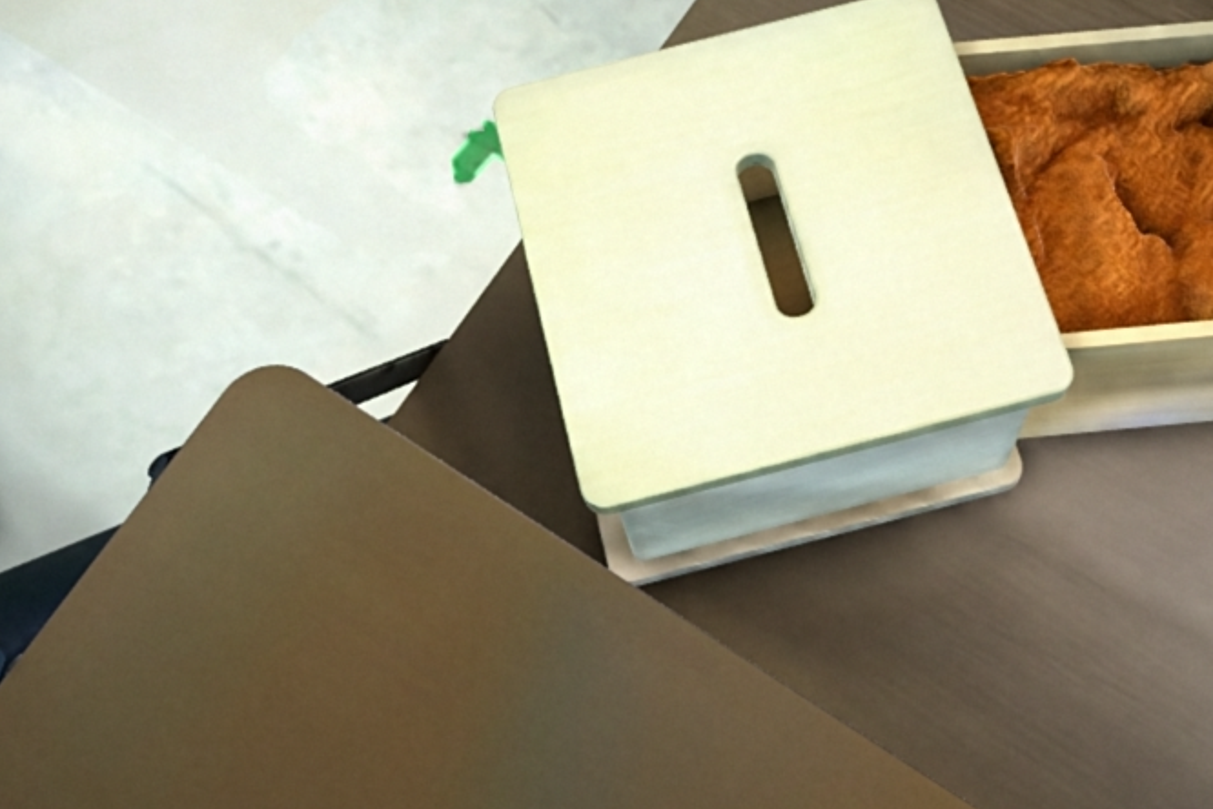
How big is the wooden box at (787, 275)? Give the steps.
Actual size ≈ 18.0 cm
Edge pixels: (727, 32), (851, 529)
Apparent size = √((851 − 727)² + (529 − 32)²) = 512 px
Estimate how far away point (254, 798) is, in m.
0.461
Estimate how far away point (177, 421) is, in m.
1.401
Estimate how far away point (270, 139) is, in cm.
150.8
